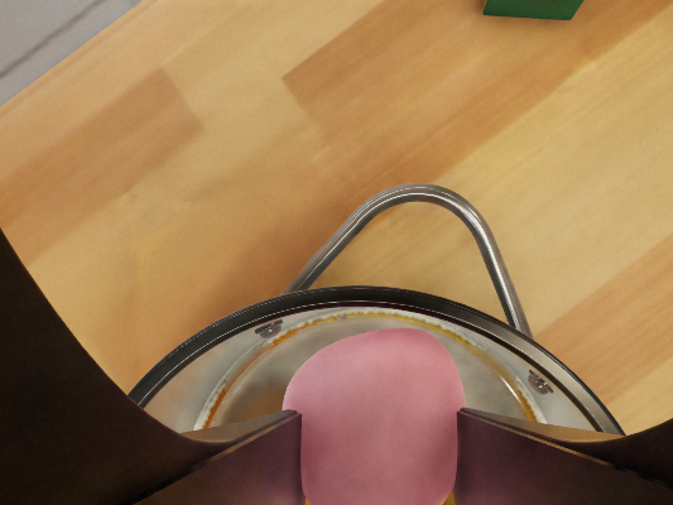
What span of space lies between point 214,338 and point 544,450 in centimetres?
7.6

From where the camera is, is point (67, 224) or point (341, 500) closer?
point (341, 500)

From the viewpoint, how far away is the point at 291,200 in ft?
0.60

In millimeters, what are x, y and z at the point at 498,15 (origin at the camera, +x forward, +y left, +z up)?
(179, -54, 79)

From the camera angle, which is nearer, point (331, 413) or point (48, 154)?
point (331, 413)

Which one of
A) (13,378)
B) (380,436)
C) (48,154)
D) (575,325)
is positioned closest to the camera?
(13,378)

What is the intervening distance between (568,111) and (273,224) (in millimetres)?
105

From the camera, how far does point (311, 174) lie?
184 millimetres

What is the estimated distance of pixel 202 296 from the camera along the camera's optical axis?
0.18 meters

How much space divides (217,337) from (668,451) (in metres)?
0.09

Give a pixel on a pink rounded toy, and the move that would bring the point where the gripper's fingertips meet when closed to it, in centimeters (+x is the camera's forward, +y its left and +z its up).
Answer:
(352,450), offset (-2.3, 0.5, 0.3)

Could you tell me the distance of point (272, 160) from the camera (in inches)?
7.30

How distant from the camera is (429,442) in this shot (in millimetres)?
102

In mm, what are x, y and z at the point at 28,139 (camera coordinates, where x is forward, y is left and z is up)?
(195, 107, 39)

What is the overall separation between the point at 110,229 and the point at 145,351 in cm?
4.4

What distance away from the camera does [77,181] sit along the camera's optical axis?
7.56 inches

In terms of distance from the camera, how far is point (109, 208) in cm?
19.0

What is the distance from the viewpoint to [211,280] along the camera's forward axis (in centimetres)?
18.5
